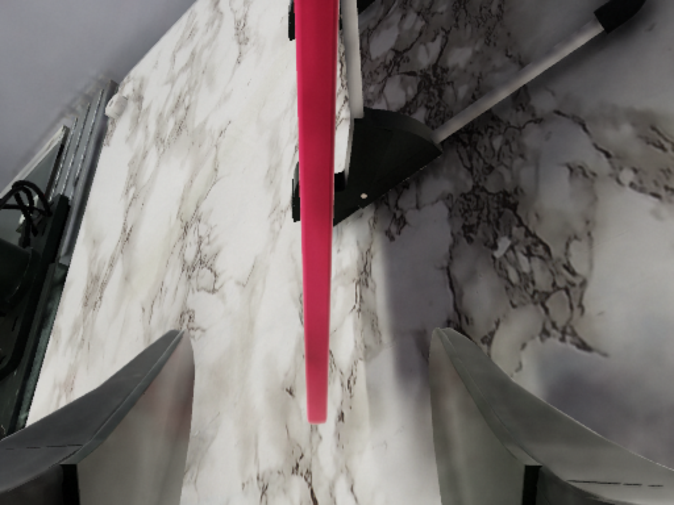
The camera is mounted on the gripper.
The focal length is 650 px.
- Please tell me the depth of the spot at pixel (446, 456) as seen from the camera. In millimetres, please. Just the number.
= 128
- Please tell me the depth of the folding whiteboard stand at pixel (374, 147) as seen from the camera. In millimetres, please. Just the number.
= 274
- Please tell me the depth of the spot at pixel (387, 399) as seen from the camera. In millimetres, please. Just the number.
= 242
